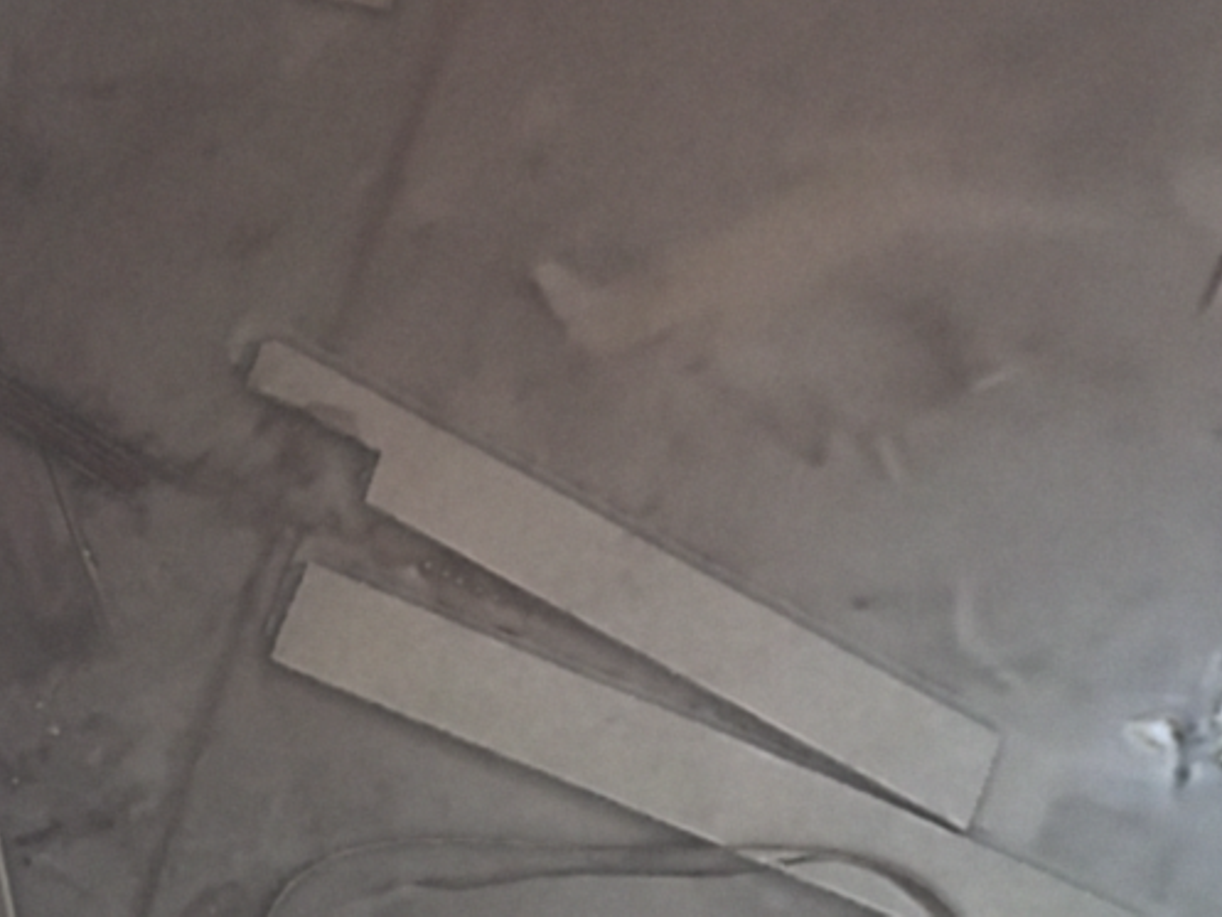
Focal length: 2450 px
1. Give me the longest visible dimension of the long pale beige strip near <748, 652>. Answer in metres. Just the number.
0.77
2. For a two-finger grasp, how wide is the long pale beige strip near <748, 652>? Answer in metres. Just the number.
0.10
